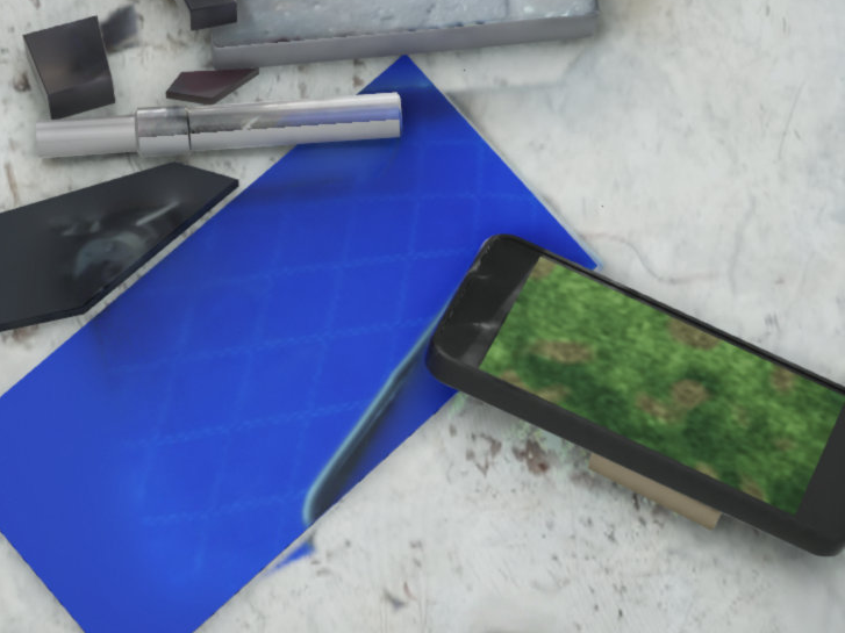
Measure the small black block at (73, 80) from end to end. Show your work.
Actual span ≈ 3.5 cm
Opposite edges: (59, 25), (82, 112)
Span in pixels = √((82 − 59)² + (112 − 25)²) = 90 px
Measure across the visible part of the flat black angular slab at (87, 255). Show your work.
Actual span ≈ 4.4 cm
Opposite edges: (69, 192), (101, 299)
Span in pixels = √((101 − 69)² + (299 − 192)²) = 112 px
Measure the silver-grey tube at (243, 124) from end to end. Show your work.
Actual span ≈ 13.9 cm
Opposite edges: (37, 139), (402, 114)
Span in pixels = √((402 − 37)² + (139 − 114)²) = 366 px
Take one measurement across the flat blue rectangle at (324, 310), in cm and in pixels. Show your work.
Actual span ≈ 24.0 cm
Opposite edges: (32, 571), (498, 156)
Span in pixels = √((498 − 32)² + (571 − 156)²) = 624 px
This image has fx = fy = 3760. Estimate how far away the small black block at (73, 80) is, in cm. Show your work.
Depth = focal length × actual span / span in pixels = 3760 × 3.5 / 90 = 146.2 cm
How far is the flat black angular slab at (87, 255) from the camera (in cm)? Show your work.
Depth = focal length × actual span / span in pixels = 3760 × 4.4 / 112 = 147.7 cm
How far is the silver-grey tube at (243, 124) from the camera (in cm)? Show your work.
Depth = focal length × actual span / span in pixels = 3760 × 13.9 / 366 = 142.8 cm
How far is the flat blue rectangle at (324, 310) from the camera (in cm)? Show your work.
Depth = focal length × actual span / span in pixels = 3760 × 24.0 / 624 = 144.6 cm
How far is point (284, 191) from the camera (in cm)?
144.3
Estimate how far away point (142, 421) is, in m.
1.412
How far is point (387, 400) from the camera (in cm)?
141.5
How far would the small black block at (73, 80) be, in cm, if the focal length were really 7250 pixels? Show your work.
Depth = focal length × actual span / span in pixels = 7250 × 3.5 / 90 = 281.9 cm
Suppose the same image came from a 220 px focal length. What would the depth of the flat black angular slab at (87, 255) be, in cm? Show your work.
Depth = focal length × actual span / span in pixels = 220 × 4.4 / 112 = 8.6 cm
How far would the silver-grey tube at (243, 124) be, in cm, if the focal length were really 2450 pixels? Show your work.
Depth = focal length × actual span / span in pixels = 2450 × 13.9 / 366 = 93.0 cm
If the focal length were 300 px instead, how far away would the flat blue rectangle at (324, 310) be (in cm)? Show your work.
Depth = focal length × actual span / span in pixels = 300 × 24.0 / 624 = 11.5 cm
